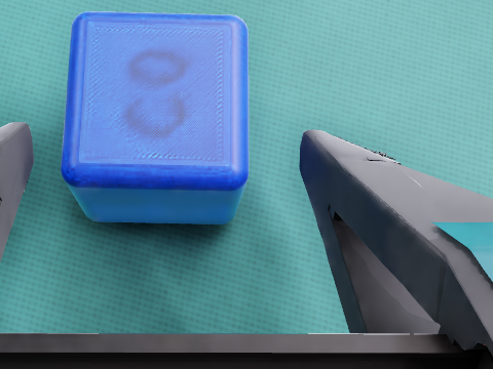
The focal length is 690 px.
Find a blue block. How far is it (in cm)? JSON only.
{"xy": [141, 86], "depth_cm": 14.6}
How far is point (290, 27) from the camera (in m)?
0.195
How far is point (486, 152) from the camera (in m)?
0.186
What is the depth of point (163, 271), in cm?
17.6
